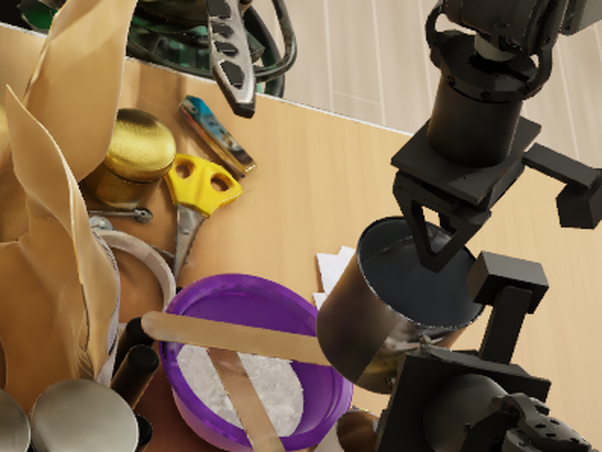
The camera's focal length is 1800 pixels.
the kraft paper bag located at (59, 282) camera distance ... 1.3m
the yellow scissors located at (190, 219) vs point (511, 155) closest ... point (511, 155)
point (293, 47) or point (398, 302) farther away ... point (293, 47)
distance from point (293, 47) to the yellow scissors located at (190, 219) ... 0.3m
camera range to point (407, 266) ... 1.3m
more distant of point (529, 232) / point (55, 387) ... point (529, 232)
point (206, 222) distance from lens ... 1.5m
